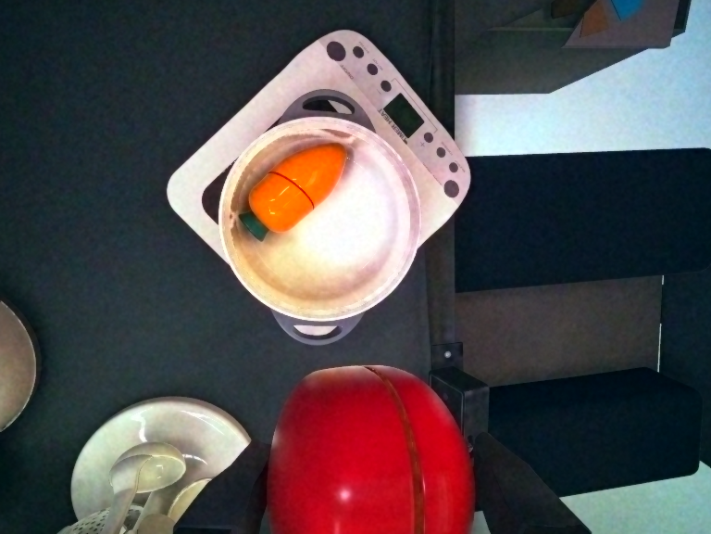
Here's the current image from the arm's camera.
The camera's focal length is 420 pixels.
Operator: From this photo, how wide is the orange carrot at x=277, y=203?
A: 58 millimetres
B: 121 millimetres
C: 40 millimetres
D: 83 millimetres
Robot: C: 40 millimetres
